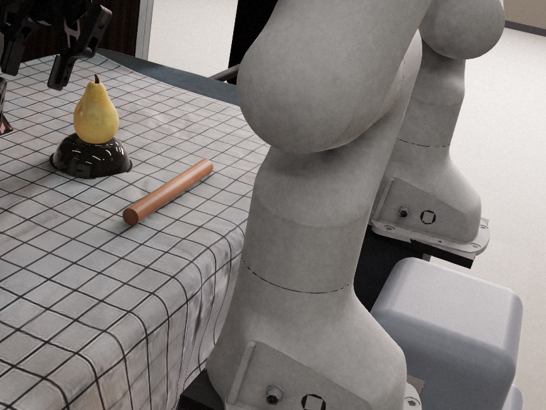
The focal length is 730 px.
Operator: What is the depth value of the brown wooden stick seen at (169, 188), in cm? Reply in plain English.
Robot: Estimated at 108.1 cm.
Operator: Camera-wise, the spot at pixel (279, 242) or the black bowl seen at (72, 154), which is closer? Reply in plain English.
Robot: The spot at pixel (279, 242) sits closer.
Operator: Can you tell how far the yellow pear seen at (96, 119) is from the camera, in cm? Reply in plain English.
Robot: Around 110.5 cm.
